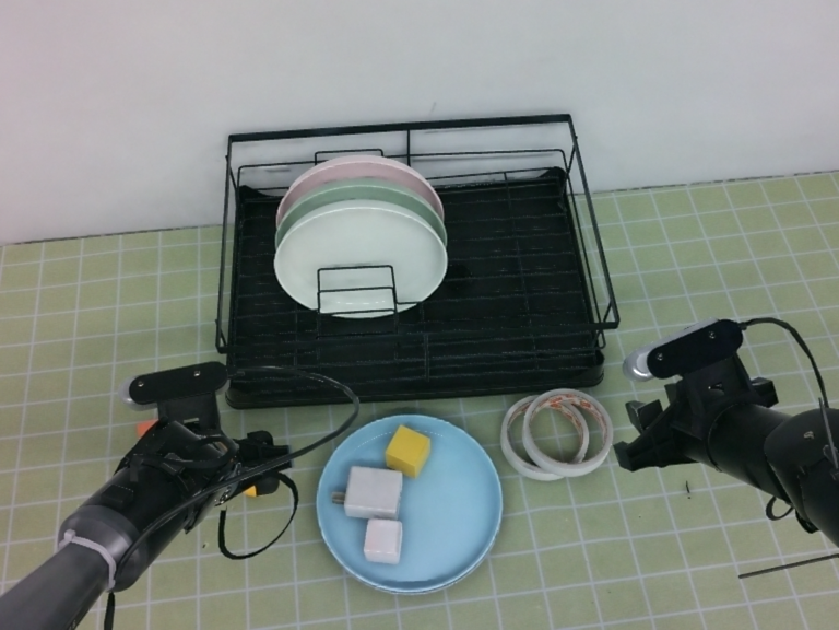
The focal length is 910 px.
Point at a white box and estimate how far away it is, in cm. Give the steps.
Pixel: (365, 499)
Opposite edges: (346, 490), (400, 496)
Apparent size = sqrt((400 - 346)**2 + (496 - 490)**2) = 54 px
Actual size ~ 5.4 cm
Depth = focal length * actual size / apparent size = 910 * 5.4 / 54 = 91.0 cm
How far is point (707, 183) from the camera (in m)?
1.197
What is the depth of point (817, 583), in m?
0.875
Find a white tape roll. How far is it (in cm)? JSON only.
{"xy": [528, 468], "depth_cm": 92.4}
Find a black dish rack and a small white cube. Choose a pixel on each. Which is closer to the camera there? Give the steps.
Black dish rack: at (508, 266), depth ~ 107.3 cm
Small white cube: at (379, 532), depth ~ 86.3 cm
Compare the depths: 86.3 < 107.3
Closer: small white cube
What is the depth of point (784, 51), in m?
1.017
